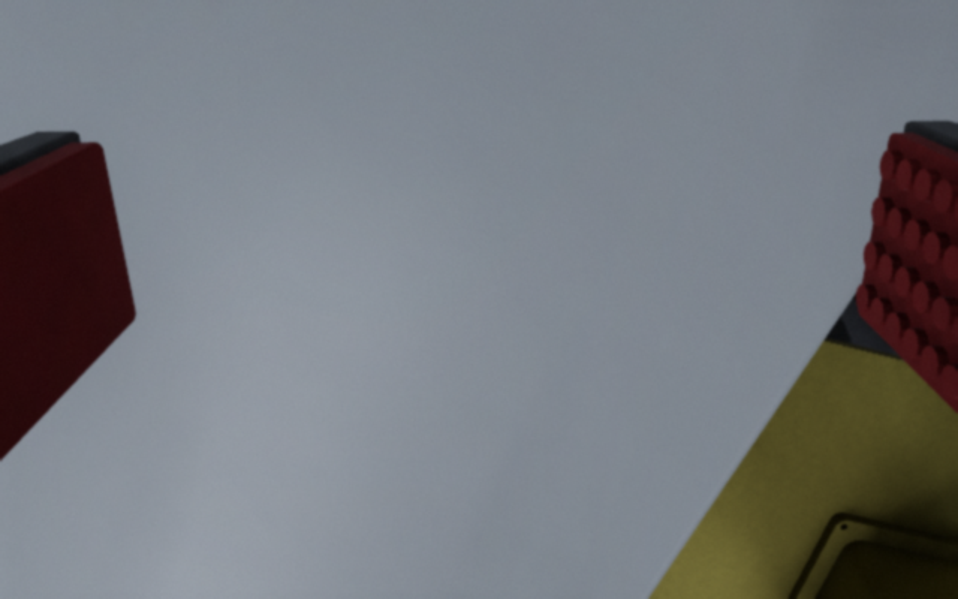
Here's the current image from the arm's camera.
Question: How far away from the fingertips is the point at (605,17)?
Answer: ~88 mm.

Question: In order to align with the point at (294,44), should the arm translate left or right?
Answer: Left.

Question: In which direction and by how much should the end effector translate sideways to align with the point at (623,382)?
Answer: Right: 35 mm.

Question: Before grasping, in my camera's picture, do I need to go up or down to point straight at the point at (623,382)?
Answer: Down.

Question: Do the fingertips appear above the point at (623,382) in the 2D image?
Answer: Yes.

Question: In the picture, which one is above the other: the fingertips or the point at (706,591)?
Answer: The fingertips.

